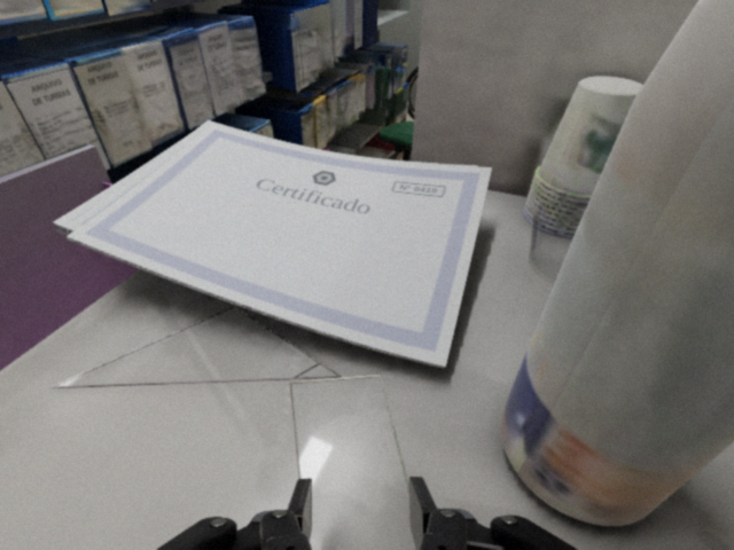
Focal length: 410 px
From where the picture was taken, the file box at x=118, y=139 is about 100.8 centimeters away.
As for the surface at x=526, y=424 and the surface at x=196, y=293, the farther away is the surface at x=196, y=293.
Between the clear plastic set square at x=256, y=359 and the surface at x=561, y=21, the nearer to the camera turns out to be the clear plastic set square at x=256, y=359.
